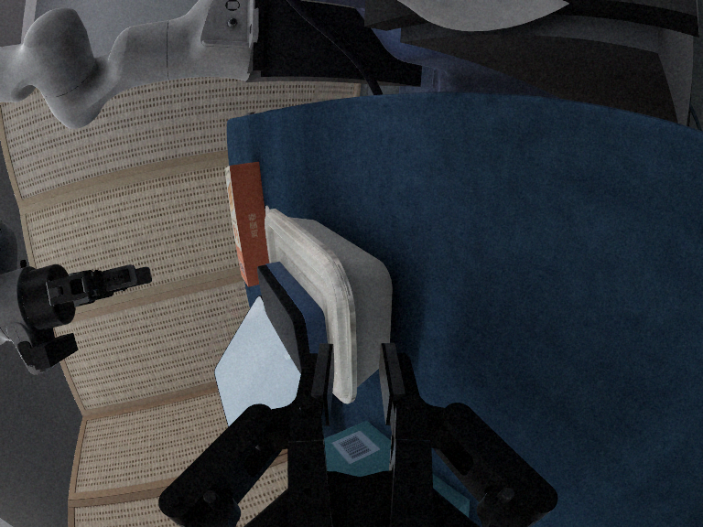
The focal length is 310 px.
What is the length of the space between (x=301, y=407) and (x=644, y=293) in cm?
13.3

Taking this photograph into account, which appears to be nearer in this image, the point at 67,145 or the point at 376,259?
the point at 376,259

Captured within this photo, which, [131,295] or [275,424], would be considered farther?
[131,295]

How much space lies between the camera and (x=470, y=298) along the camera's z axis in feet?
0.496

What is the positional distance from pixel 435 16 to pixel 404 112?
6.7 cm

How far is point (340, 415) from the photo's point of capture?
16.05 inches

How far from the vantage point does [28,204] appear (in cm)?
78.8

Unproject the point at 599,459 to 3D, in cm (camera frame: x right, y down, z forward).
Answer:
(11.1, 8.8, 8.6)

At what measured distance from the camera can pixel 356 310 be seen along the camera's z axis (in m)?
0.191

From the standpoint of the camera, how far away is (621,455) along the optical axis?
0.250 feet

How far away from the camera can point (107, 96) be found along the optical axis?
0.346 metres

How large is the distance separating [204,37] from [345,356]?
1.582 feet

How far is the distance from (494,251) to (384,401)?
0.281 feet

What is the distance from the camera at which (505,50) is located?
12.1 centimetres

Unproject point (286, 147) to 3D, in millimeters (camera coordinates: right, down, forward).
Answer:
(-82, -144, 360)

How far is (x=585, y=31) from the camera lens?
0.064 metres

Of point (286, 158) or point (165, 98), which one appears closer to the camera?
point (286, 158)
